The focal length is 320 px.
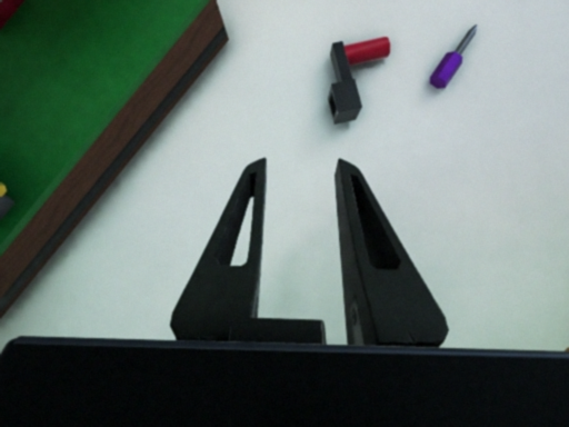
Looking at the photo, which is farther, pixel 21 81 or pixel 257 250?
pixel 21 81

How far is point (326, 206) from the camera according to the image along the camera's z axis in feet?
0.71

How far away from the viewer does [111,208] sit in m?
0.22

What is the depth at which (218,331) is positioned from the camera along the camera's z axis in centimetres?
6.6

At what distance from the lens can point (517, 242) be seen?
215 millimetres

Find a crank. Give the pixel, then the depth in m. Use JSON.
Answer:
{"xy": [365, 50], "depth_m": 0.203}

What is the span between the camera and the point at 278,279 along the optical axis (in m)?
0.21

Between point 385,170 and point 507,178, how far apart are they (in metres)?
0.08

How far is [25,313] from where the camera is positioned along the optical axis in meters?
0.21

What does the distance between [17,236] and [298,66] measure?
194 millimetres

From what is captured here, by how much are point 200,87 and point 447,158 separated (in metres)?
0.17

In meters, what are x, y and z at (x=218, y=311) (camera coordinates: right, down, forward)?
(-0.014, 0.021, 0.069)

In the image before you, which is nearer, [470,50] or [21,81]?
[21,81]

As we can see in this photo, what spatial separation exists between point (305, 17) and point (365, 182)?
0.531 feet

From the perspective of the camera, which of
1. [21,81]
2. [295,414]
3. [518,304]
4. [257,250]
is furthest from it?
[518,304]

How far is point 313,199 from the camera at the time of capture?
8.48 inches

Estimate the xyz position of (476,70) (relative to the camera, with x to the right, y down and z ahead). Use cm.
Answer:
(13.0, -9.7, 21.6)

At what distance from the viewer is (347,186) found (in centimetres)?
10.9
